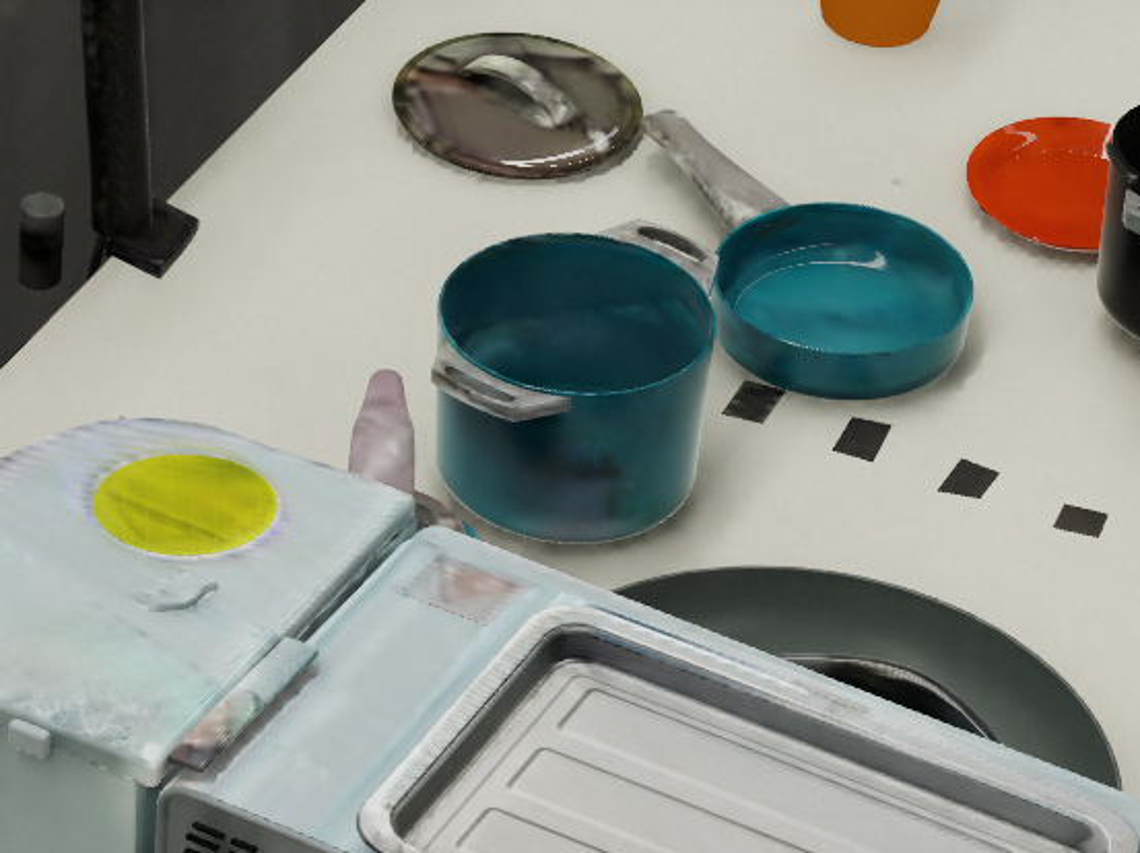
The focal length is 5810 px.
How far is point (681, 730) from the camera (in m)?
1.97
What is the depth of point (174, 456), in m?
2.04
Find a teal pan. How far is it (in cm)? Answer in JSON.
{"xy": [903, 305], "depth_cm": 250.9}
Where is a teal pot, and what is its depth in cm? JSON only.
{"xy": [590, 411], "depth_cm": 230.9}
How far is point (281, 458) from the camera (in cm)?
204.6
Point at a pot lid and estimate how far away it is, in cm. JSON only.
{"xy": [499, 110], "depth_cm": 258.5}
